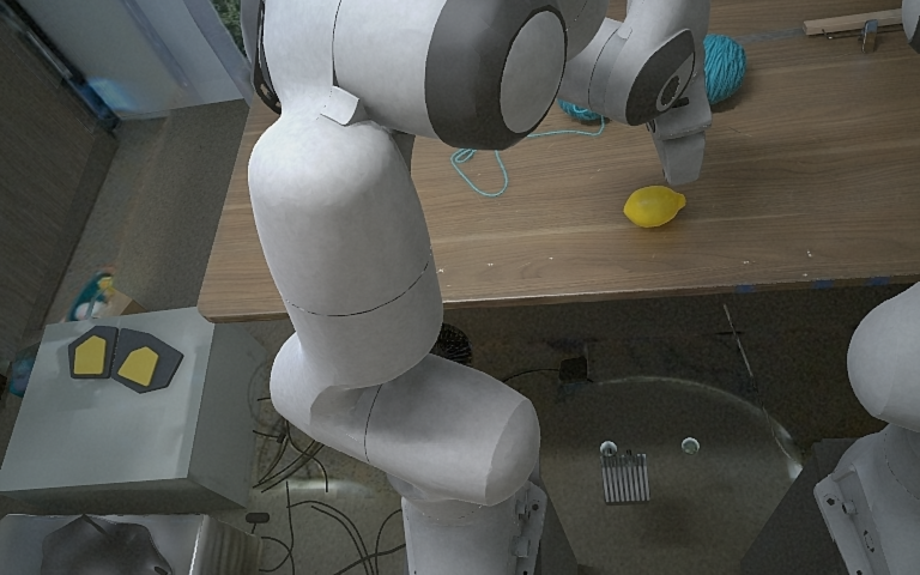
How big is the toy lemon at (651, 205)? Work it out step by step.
Real size ~ 6.9 cm
Edges: (635, 223), (669, 188)
Size in the image = sqrt((669 - 635)**2 + (223 - 188)**2) = 49 px
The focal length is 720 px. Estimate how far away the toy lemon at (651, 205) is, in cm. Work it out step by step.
Depth = focal length * real size / size in the image = 720 * 6.9 / 49 = 101.4 cm
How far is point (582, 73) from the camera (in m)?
0.745
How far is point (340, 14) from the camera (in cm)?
39.9
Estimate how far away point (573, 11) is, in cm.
51.1
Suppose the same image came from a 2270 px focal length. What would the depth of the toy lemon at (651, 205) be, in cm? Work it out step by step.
Depth = focal length * real size / size in the image = 2270 * 6.9 / 49 = 319.7 cm
